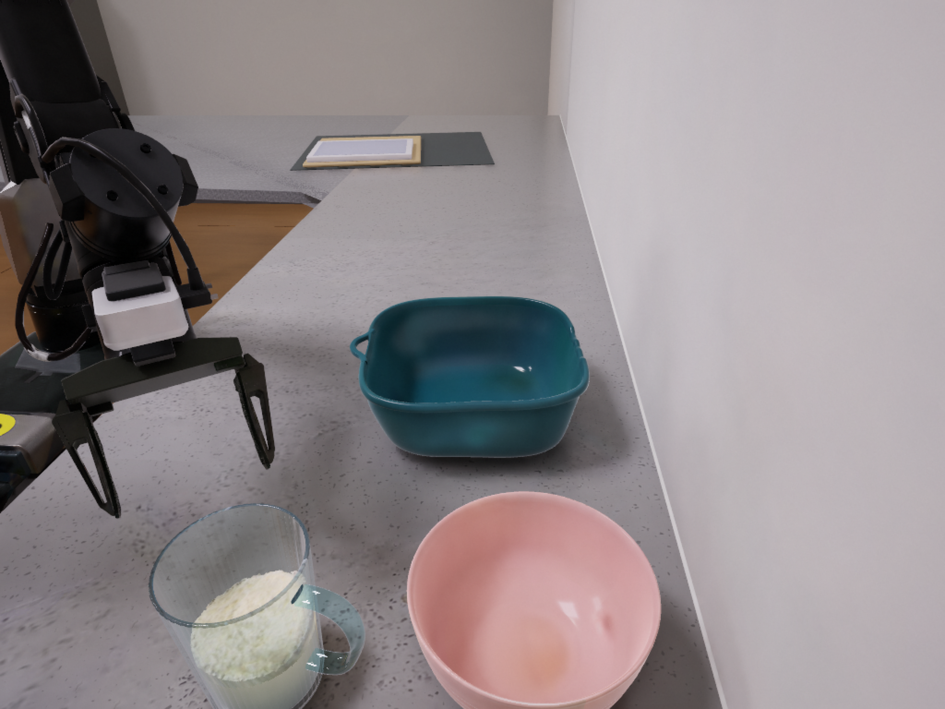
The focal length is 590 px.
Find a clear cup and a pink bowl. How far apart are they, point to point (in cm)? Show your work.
Clear cup: at (258, 649), depth ≈ 30.9 cm
Pink bowl: at (544, 559), depth ≈ 42.5 cm
Offset in the image plane ≈ 16.3 cm
Depth offset = 42.5 - 30.9 = 11.6 cm
Total distance = √(offset in the image plane² + depth offset²) = √(16.3² + 11.6²) = 20.0 cm
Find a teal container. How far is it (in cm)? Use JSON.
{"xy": [484, 366], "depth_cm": 67.9}
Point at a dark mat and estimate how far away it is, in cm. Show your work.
Location: (433, 144)
Opposite edges: (302, 153), (488, 147)
Span in pixels = √((488 - 302)² + (153 - 147)²) = 186 px
Actual span ≈ 52.1 cm
Depth = focal length · actual span / span in pixels = 590 · 52.1 / 186 = 165.3 cm
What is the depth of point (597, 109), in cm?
107.1
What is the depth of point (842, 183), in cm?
24.5
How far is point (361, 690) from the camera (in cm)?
36.9
